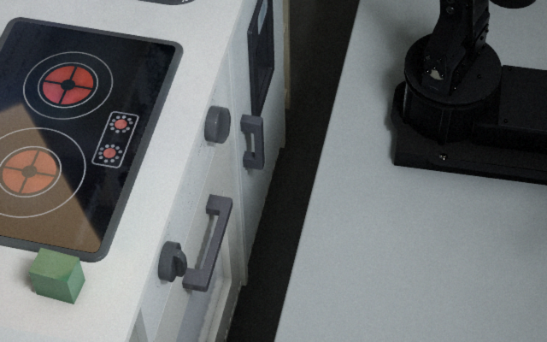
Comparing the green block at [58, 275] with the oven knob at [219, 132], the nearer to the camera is the green block.
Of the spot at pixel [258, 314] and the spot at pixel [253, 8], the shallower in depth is the spot at pixel [253, 8].
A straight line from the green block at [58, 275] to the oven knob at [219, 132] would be 29.0 cm long.
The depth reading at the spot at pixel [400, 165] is 123.2 cm.
